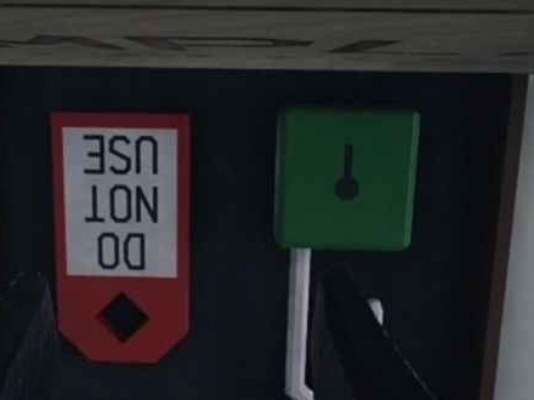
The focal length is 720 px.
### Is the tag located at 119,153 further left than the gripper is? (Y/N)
Y.

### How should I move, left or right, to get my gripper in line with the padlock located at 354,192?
right

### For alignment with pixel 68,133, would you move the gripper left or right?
left

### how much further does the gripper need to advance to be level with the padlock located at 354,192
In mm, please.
44

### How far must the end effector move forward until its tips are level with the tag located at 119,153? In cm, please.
5.9

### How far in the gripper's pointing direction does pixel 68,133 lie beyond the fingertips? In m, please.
0.062

